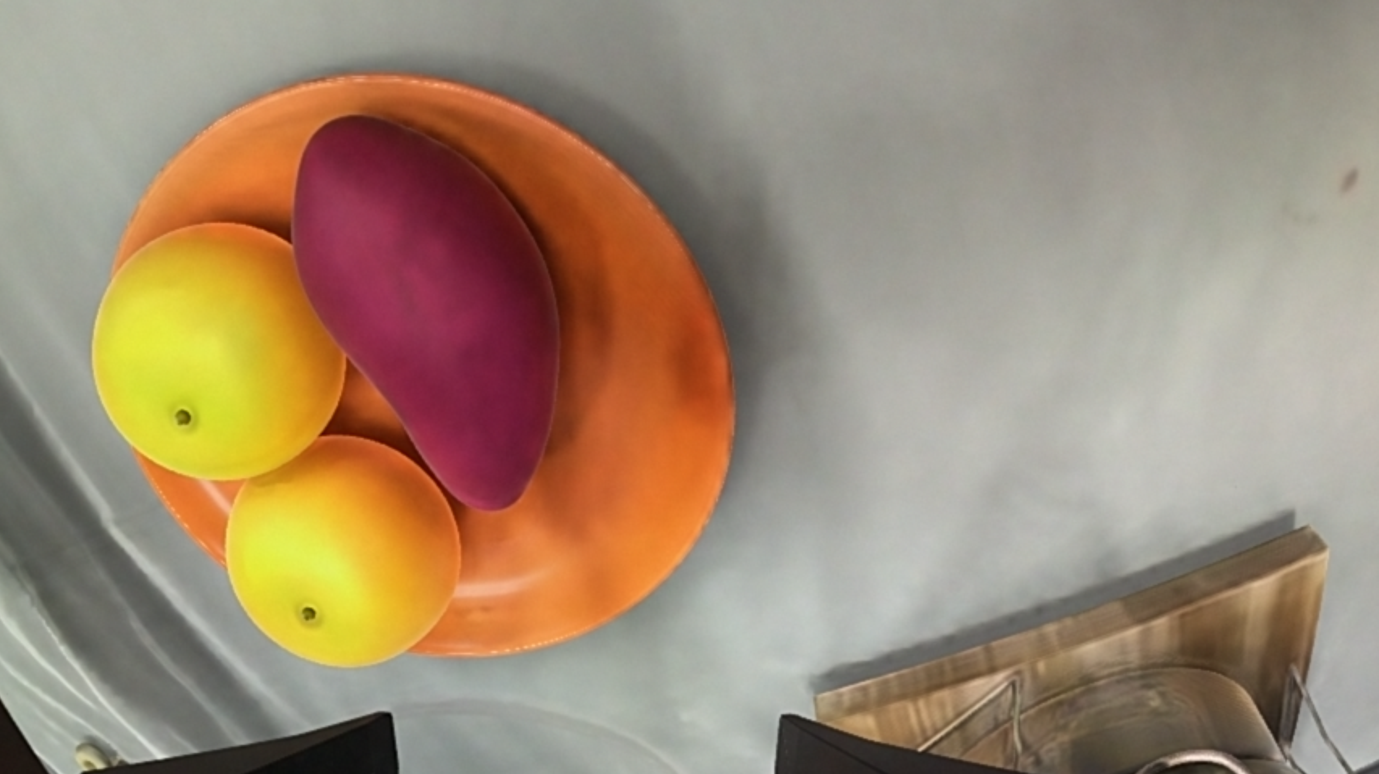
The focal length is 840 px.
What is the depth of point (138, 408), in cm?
19.5
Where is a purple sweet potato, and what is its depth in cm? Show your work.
Location: (463, 351)
Endpoints: (353, 363), (529, 231)
Apparent size = √((529 - 353)² + (363 - 231)²) = 220 px
Real size ≈ 5.3 cm
Distance = focal length · real size / apparent size = 840 · 5.3 / 220 = 20.2 cm
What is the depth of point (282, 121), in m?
0.198
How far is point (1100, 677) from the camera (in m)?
0.269
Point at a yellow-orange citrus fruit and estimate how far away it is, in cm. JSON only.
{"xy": [178, 323], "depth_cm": 18.3}
